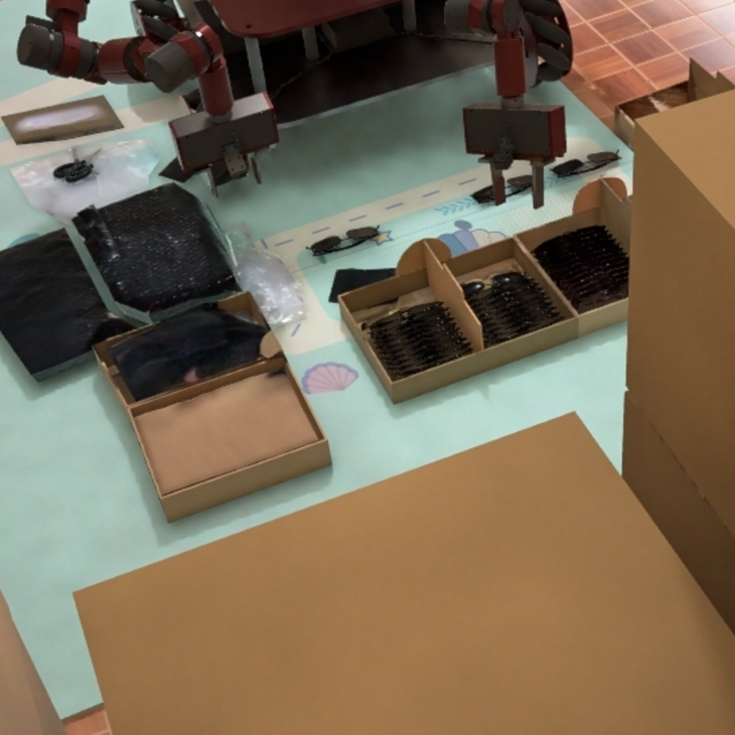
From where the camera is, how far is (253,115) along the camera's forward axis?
2.156 m

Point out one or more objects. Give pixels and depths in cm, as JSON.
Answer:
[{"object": "cardboard box", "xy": [271, 471], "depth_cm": 202.7}]

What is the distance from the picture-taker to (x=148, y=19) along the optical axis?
2.700 metres

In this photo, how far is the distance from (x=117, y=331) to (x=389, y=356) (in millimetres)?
447

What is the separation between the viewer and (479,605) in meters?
1.146

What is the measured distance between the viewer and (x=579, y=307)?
2212mm

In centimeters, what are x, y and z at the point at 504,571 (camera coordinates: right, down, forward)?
(11.4, 17.1, 116.8)

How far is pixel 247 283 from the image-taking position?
2.376 meters

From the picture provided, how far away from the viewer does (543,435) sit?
1.272 meters

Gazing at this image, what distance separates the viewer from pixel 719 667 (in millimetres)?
1081

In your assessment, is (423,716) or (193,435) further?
(193,435)

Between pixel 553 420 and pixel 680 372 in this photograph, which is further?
pixel 553 420

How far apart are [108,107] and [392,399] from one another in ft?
3.462

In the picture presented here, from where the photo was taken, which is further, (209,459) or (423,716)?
(209,459)

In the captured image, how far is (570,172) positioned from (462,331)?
0.458 meters

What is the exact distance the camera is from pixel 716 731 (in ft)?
3.418

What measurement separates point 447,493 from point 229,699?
10.57 inches

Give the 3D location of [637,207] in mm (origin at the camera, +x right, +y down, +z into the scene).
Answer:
(221, -131, 1145)
